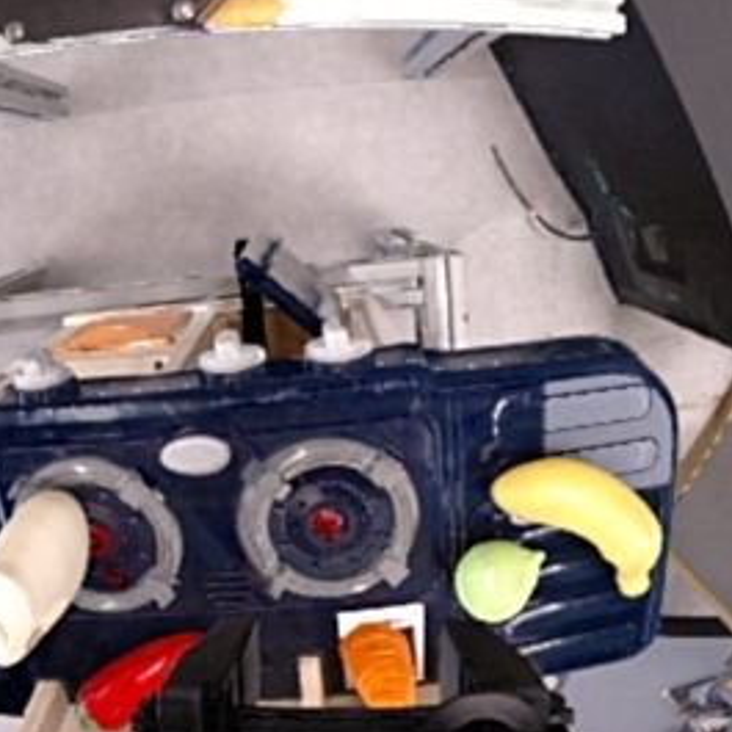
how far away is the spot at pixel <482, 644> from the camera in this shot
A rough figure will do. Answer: About 16 cm.
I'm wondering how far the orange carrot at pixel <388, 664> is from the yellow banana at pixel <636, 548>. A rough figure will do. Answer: About 13 cm.
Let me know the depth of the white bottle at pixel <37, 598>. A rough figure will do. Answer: About 22 cm.
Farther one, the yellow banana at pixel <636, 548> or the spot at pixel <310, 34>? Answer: The spot at pixel <310, 34>.
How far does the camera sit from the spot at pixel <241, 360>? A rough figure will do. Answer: About 29 cm.
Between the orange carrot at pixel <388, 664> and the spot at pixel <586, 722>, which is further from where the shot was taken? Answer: The spot at pixel <586, 722>.
